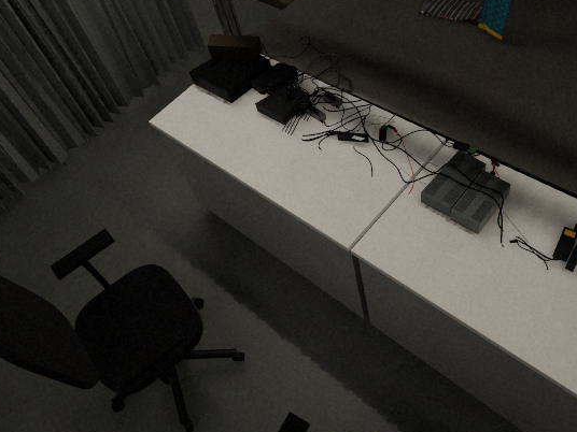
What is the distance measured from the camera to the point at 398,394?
2406 mm

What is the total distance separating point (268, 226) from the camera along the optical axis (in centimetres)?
253.8

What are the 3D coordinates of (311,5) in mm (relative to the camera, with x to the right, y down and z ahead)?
(118, -1073, 2853)

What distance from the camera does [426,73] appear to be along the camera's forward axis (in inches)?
95.16

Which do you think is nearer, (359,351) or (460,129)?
(460,129)

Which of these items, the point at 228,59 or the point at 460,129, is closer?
the point at 460,129

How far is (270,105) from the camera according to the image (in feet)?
7.965

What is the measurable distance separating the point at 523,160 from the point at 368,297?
2.599 feet

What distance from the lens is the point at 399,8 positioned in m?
2.707

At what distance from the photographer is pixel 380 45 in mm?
2578

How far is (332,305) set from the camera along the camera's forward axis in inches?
106.39

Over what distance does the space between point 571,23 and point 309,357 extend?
1875 mm

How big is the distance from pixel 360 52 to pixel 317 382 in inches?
59.42

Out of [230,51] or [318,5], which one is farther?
[318,5]

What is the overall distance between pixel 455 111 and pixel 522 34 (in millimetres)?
536

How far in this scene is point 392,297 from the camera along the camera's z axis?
6.892 ft

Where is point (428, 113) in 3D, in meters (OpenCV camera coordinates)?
(0.573, -0.419, 2.285)

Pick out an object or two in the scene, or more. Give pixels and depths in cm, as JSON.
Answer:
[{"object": "flat black box", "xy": [280, 109], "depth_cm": 240.5}, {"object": "carton", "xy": [221, 51], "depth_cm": 260.0}, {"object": "power supply", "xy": [473, 215], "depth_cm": 191.4}, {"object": "computer", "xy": [237, 77], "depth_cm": 254.1}, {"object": "pyjama trousers", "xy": [495, 17], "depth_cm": 235.5}]
